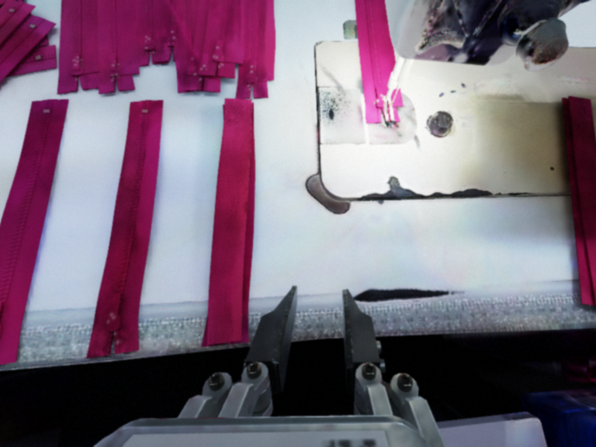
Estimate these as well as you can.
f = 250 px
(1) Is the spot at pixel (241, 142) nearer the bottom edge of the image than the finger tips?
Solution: Nope.
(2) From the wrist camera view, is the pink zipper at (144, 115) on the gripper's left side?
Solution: Yep.
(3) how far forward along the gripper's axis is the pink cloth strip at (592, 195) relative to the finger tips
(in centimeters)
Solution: The pink cloth strip at (592, 195): 8.7 centimeters.
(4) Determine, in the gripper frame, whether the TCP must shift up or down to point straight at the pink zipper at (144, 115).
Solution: It's up in the gripper's frame.
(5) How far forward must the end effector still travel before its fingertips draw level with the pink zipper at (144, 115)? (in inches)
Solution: Around 4.6 inches forward.
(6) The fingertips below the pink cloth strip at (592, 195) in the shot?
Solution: Yep.
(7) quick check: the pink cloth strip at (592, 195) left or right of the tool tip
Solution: It's right for the pink cloth strip at (592, 195).
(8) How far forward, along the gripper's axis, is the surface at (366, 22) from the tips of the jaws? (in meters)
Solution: Approx. 0.213 meters.
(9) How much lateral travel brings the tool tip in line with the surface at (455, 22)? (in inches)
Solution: About 3.0 inches right, I think.
